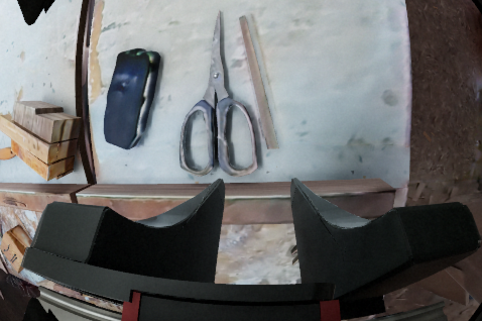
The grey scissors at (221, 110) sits 5.2 in from the gripper's fingertips.
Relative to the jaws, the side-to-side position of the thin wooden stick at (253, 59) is 0.3 in to the left.
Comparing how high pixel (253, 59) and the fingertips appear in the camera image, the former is higher.
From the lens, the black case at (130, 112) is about 9.5 in away.
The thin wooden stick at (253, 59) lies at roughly 9.7 in from the camera.
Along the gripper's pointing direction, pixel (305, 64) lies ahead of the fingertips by 6.3 in.
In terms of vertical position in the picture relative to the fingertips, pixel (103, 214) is further down.
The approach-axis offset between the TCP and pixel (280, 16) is 7.7 in.
